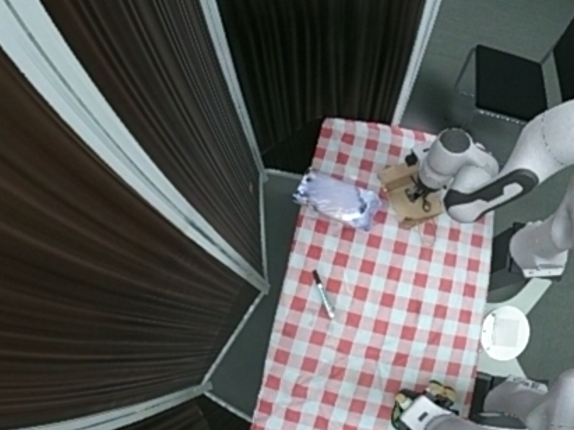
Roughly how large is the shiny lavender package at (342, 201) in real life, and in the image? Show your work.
Physical span ~ 24.0 cm
Opposite edges: (300, 184), (374, 214)
Span in pixels = sqrt((374 - 300)**2 + (214 - 184)**2) = 80 px
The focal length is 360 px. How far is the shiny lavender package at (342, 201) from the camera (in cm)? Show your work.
Depth = focal length * physical span / span in pixels = 360 * 24.0 / 80 = 108.0 cm
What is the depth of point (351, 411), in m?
0.828
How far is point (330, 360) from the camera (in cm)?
89.2
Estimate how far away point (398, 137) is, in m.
1.212
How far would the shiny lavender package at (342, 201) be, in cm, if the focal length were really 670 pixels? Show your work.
Depth = focal length * physical span / span in pixels = 670 * 24.0 / 80 = 201.0 cm
